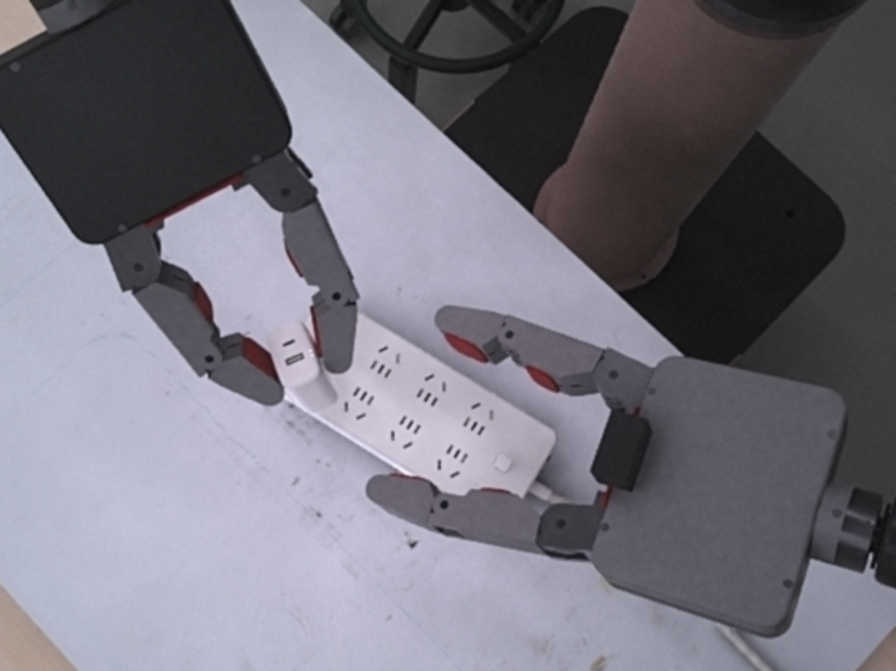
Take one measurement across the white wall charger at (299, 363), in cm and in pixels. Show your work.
True size ≈ 6.7 cm
Edge pixels: (280, 325), (322, 410)
Apparent size = √((322 - 280)² + (410 - 325)²) = 95 px
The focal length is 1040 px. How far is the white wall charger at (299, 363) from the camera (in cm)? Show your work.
Depth = focal length · true size / apparent size = 1040 · 6.7 / 95 = 73.3 cm
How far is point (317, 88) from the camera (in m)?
0.880
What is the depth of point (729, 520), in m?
0.592
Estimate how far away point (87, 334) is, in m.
0.834
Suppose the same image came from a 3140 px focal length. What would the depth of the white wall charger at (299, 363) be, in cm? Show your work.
Depth = focal length · true size / apparent size = 3140 · 6.7 / 95 = 221.5 cm
